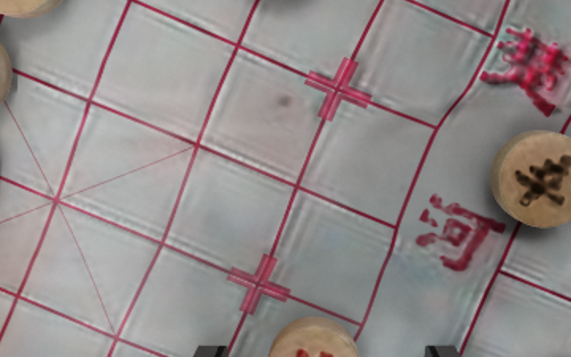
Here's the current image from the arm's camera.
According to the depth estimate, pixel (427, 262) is 16.7 cm from the camera.
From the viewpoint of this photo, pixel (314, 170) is 16.5 cm away.
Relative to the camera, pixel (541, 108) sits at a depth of 15.9 cm.
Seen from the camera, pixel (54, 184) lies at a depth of 16.9 cm.
